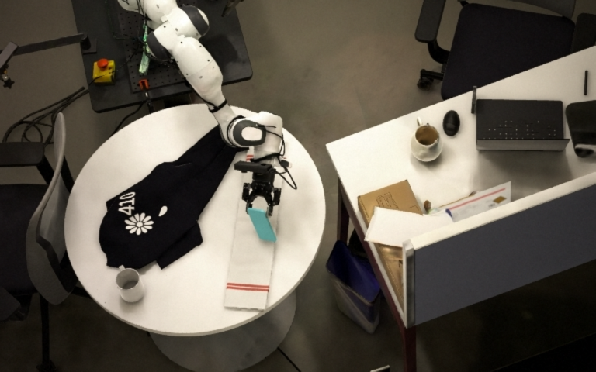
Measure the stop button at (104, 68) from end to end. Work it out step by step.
Physical size ≈ 10.6 cm
Opposite edges: (104, 58), (104, 86)
Size in the image = 86 - 58 = 28 px
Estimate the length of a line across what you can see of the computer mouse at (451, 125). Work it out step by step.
Physical size ≈ 9.6 cm
Opposite edges: (451, 110), (451, 136)
Size in the image = 136 - 110 = 26 px
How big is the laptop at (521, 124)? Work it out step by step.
Physical size ≈ 30.2 cm
Opposite edges: (476, 124), (563, 125)
Size in the image = sqrt((563 - 476)^2 + (125 - 124)^2) = 87 px
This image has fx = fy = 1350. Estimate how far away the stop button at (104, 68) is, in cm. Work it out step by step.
Depth = focal length * physical size / size in the image = 1350 * 10.6 / 28 = 511.1 cm
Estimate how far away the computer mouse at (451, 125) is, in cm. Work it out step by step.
Depth = focal length * physical size / size in the image = 1350 * 9.6 / 26 = 498.5 cm
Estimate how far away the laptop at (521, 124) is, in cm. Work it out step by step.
Depth = focal length * physical size / size in the image = 1350 * 30.2 / 87 = 468.6 cm
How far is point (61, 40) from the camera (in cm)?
493.9
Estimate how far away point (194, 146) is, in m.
4.800
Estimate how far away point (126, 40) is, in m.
5.053
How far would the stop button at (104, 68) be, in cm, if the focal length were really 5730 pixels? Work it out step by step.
Depth = focal length * physical size / size in the image = 5730 * 10.6 / 28 = 2169.2 cm
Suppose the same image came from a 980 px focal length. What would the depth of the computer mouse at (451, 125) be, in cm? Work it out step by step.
Depth = focal length * physical size / size in the image = 980 * 9.6 / 26 = 361.8 cm
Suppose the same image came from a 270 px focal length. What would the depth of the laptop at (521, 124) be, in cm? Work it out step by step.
Depth = focal length * physical size / size in the image = 270 * 30.2 / 87 = 93.7 cm
